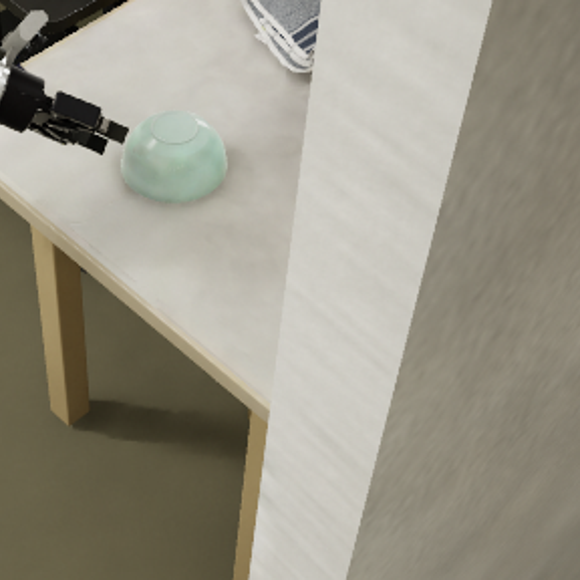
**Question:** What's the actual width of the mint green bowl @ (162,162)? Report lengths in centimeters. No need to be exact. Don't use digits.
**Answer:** Fourteen centimetres.

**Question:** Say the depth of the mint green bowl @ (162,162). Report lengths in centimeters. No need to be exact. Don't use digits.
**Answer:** One hundred seventy-four centimetres.

